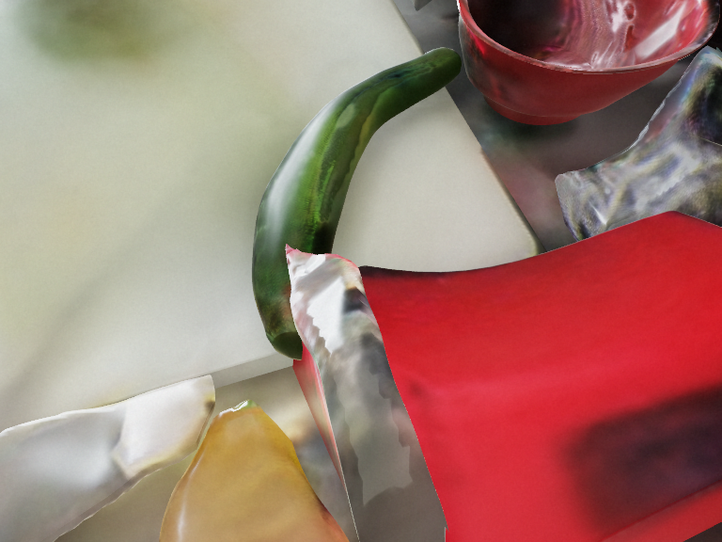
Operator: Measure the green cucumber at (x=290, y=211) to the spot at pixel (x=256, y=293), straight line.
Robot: The straight-line distance between the green cucumber at (x=290, y=211) and the spot at pixel (x=256, y=293) is 5.3 centimeters.
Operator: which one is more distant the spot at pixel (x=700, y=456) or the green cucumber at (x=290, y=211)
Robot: In terms of distance to the camera, between the spot at pixel (x=700, y=456) and the green cucumber at (x=290, y=211) the larger belongs to the green cucumber at (x=290, y=211).
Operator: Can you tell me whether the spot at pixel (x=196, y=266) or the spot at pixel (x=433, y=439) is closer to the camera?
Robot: Of the spot at pixel (x=196, y=266) and the spot at pixel (x=433, y=439), the one in front from the camera's view is the spot at pixel (x=433, y=439).
